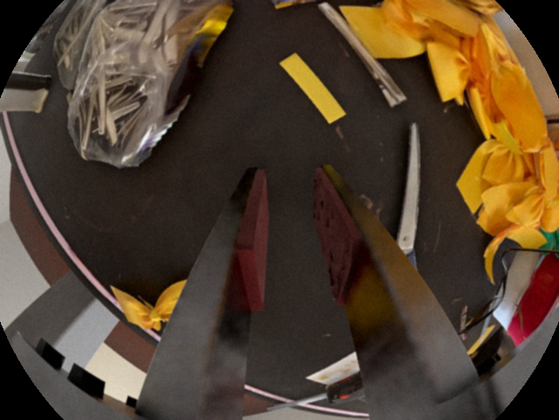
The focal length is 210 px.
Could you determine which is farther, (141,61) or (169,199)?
(169,199)

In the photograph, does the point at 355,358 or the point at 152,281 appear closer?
the point at 152,281

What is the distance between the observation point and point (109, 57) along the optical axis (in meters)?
0.066

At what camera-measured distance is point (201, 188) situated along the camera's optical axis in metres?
0.111

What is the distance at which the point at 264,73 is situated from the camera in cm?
9.2

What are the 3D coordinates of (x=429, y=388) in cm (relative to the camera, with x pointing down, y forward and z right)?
(1.9, 1.2, 1.6)

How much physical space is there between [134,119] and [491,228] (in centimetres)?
27.6

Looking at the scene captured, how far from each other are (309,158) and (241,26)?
87 mm

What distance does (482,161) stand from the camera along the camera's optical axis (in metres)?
0.099

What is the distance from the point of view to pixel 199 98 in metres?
0.096

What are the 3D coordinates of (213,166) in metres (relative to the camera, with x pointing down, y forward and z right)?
(-0.023, 0.107, -0.036)

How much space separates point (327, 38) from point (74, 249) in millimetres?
263

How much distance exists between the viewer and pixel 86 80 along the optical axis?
0.070m

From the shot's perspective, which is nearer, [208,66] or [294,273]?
[208,66]

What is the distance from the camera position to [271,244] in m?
0.121

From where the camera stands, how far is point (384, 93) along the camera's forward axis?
0.092 m

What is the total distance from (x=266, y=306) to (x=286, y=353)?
0.207 ft
